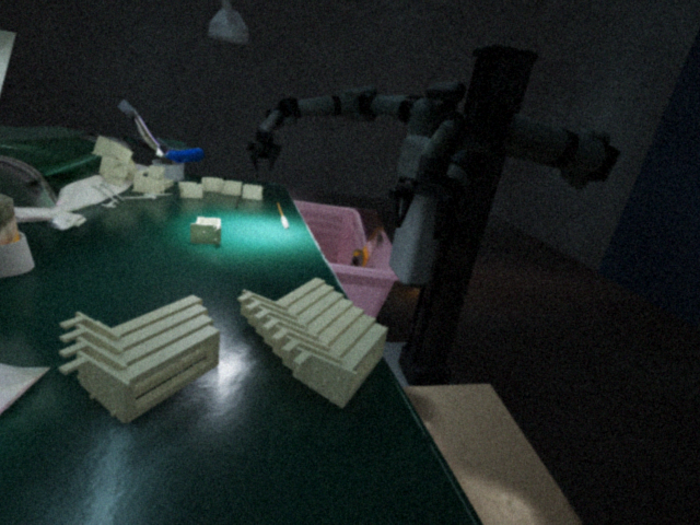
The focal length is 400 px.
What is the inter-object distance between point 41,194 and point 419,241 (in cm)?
88.0

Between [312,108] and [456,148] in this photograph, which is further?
[312,108]

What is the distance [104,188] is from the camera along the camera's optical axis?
100.7 cm

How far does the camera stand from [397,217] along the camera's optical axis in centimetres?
80.2

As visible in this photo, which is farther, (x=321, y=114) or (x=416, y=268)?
(x=321, y=114)

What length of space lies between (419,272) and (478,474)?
543 mm

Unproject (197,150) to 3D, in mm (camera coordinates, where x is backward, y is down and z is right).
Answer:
(-1260, -356, -486)

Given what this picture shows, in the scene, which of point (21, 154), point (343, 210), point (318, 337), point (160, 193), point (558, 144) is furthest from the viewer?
point (343, 210)

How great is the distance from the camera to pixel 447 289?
4.028 feet

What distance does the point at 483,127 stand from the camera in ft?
2.17

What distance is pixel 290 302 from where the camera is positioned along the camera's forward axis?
1.792 ft

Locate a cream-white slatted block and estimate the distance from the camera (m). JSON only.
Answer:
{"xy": [348, 382], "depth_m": 0.423}

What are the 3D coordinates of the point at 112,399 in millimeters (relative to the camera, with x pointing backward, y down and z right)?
(-368, 128, -222)

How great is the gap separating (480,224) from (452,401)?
0.51 metres

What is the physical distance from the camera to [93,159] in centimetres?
106.3

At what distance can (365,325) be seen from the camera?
521 millimetres

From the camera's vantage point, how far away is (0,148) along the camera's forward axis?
2.854 ft

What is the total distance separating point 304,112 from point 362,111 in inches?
7.87
